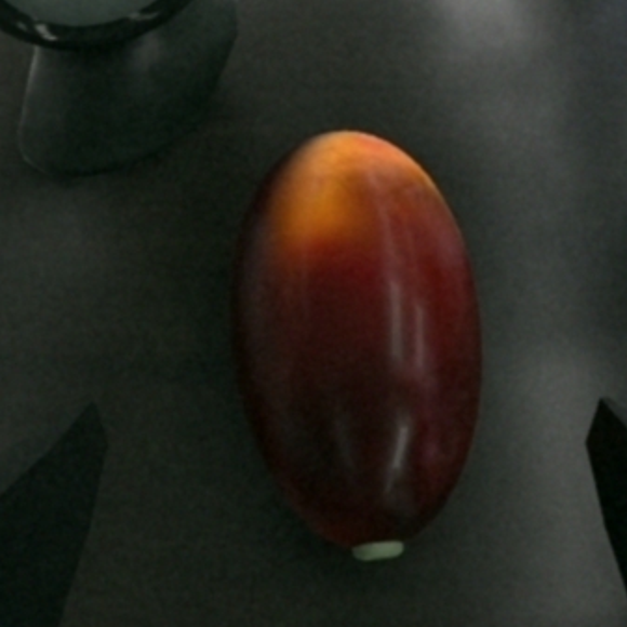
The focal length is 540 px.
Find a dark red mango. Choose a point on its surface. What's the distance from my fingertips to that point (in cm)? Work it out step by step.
Where the fingertips would meet: pixel (348, 435), depth ≈ 8.6 cm
Dark red mango: pixel (345, 335), depth ≈ 11.1 cm
Ahead = object depth - fingertip depth = 11.1 - 8.6 = 2.5 cm
Right of the fingertips ≈ 0.0 cm
Down from the fingertips ≈ -1.6 cm
Distance = √(ahead² + right² + down²) = √(2.5² + 0.0² + (-1.6)²) = 3.0 cm
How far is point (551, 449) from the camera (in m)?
0.159
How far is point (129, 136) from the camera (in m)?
0.204
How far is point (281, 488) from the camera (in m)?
0.120
